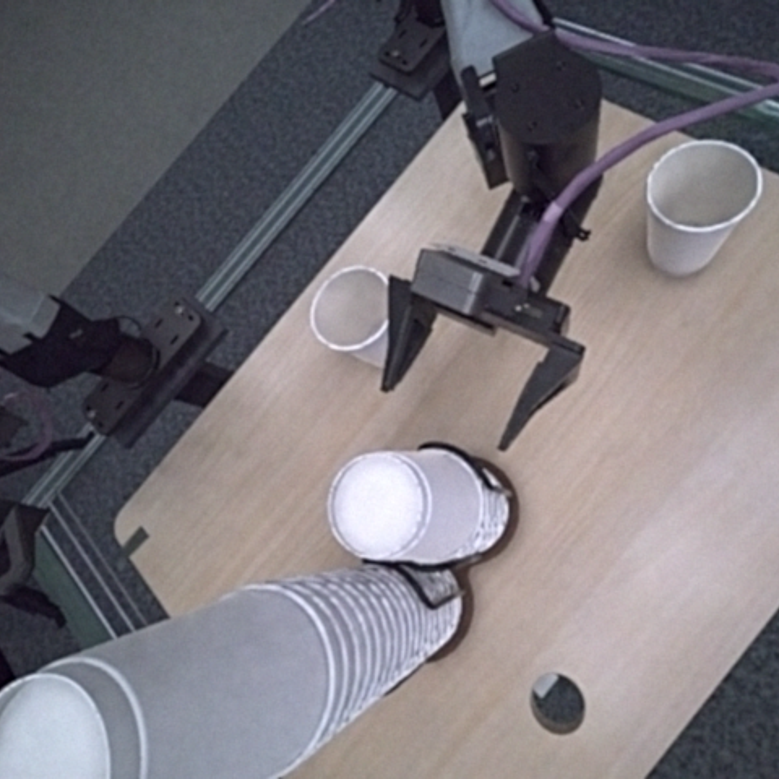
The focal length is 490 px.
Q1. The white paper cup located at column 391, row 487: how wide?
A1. Something like 6.4 centimeters.

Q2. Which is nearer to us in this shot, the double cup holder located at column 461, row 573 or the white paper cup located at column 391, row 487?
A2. The closer one is the white paper cup.

